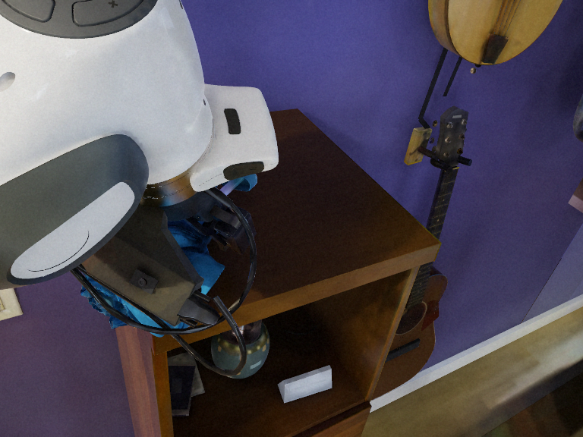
distance camera to the spot at (101, 220): 25.1 centimetres
depth of the dimmer switch at pixel (2, 297): 83.9 centimetres
camera range to the spot at (461, 76): 106.0 centimetres
the spot at (367, 341) depth (from camera): 79.1 centimetres
